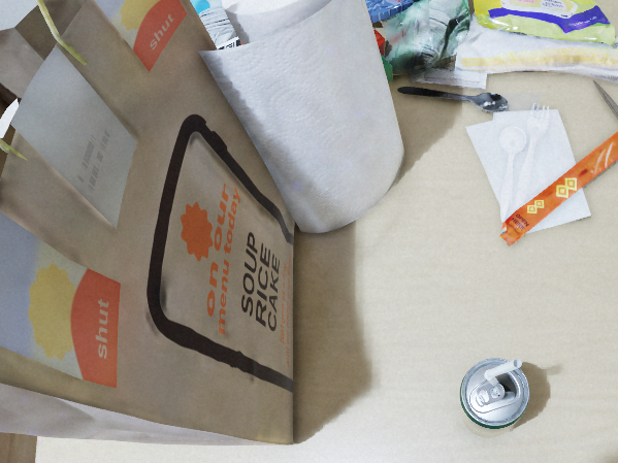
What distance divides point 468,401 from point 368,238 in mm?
248

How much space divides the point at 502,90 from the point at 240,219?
404 mm

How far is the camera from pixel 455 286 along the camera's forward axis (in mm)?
504

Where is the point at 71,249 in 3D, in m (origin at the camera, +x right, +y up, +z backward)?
(-0.122, -0.004, -0.236)

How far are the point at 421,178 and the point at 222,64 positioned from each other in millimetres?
297

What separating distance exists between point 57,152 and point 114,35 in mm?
90

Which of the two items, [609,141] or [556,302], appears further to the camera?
[609,141]

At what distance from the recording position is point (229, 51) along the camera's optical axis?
0.35 m

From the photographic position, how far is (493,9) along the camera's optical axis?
2.045 feet

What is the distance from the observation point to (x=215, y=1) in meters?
0.85

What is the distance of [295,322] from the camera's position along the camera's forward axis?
53.8cm

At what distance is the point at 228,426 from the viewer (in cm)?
34.6

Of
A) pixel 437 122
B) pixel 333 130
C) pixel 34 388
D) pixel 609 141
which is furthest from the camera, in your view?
pixel 437 122

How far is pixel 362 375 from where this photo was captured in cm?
48.7

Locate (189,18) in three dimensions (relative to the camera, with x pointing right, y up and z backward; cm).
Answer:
(-9.0, 16.2, -34.5)

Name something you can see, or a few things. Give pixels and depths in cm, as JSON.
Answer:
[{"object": "paper towel roll", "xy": [316, 108], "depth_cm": 41.6}, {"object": "yellow plastic pack", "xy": [544, 9], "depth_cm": 60.8}, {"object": "brown paper bag", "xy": [93, 240], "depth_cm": 25.3}]

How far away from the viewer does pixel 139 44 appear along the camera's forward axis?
0.30m

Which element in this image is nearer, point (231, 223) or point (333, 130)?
point (231, 223)
